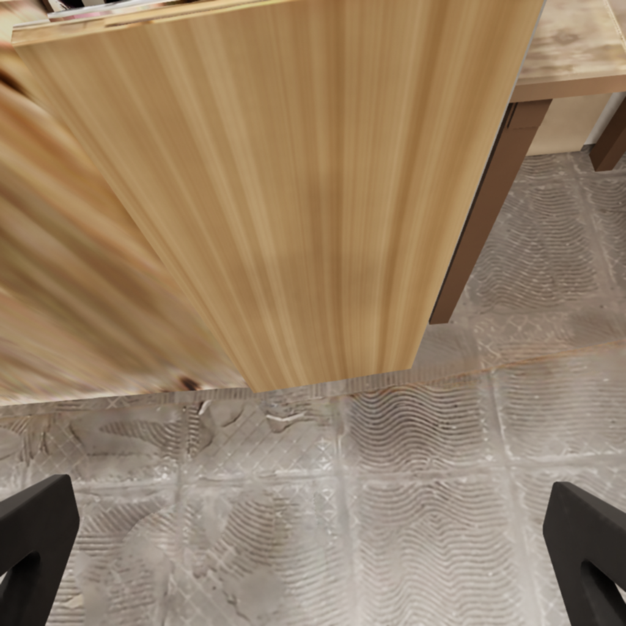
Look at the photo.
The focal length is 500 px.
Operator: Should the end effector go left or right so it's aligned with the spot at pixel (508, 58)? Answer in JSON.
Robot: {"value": "right"}
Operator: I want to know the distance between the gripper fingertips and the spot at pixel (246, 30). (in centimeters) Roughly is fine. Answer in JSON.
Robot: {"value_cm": 32}
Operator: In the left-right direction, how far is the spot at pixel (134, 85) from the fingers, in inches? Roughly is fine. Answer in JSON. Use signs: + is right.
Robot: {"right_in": -5}
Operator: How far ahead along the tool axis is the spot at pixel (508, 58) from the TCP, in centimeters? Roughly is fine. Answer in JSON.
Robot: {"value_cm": 35}
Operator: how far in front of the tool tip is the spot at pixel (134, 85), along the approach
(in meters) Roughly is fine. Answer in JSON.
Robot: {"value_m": 0.31}
